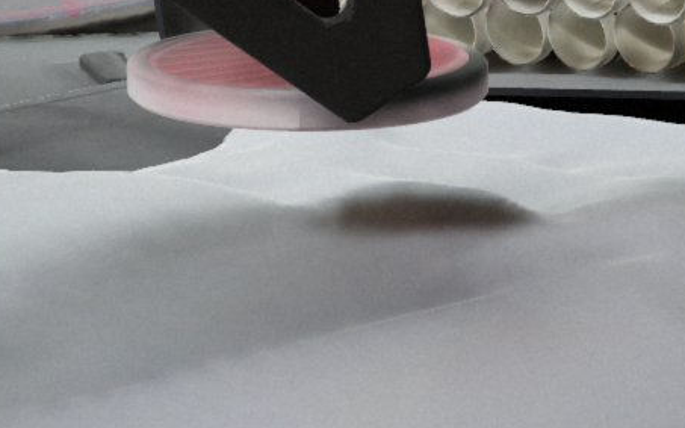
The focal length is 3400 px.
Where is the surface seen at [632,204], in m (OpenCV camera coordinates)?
(0.045, -0.001, 0.524)

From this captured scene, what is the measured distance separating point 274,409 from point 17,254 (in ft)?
0.380

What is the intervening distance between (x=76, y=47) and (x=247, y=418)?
17.09 inches

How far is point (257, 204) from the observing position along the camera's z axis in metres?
0.561

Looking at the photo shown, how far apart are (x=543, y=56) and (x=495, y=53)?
0.019m

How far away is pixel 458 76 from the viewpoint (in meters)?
0.503

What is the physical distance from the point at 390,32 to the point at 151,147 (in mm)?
259

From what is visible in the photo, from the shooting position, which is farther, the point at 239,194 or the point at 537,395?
the point at 239,194

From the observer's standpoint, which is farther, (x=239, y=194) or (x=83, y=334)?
(x=239, y=194)

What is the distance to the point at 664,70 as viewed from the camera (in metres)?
0.737

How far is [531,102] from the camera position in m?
0.773

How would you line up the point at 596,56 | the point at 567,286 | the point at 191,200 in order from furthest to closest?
the point at 596,56, the point at 191,200, the point at 567,286

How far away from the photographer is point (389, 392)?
446mm

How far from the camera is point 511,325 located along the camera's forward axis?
1.526 feet

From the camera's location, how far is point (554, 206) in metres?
0.551

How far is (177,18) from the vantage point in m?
0.799

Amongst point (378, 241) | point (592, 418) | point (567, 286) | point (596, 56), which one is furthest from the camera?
point (596, 56)

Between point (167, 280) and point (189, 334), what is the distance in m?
0.031

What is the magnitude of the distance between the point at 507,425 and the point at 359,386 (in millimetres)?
26

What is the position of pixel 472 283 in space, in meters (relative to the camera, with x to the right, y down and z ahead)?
(0.019, 0.010, 0.490)

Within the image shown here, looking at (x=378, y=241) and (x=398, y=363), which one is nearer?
(x=398, y=363)

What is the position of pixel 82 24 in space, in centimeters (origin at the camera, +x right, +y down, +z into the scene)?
(-6.8, -4.9, 88.7)

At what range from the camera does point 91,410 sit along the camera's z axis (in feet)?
1.525
